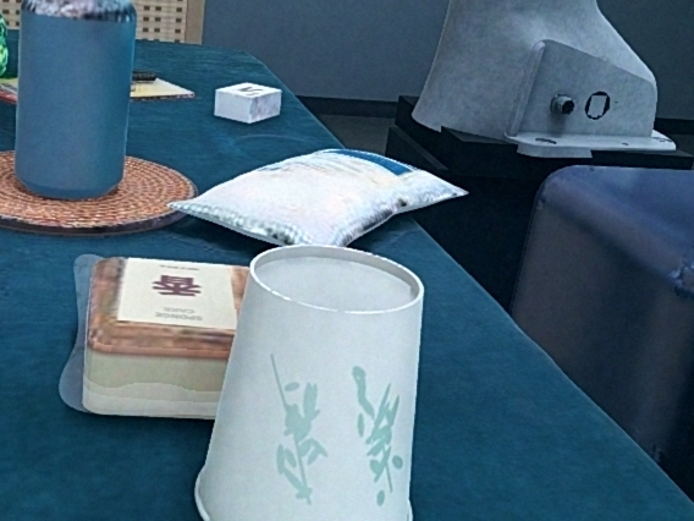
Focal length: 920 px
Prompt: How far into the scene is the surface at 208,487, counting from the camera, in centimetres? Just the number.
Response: 28.6

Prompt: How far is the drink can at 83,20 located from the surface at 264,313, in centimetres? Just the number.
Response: 29.6

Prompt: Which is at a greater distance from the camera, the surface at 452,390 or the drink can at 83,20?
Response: drink can at 83,20

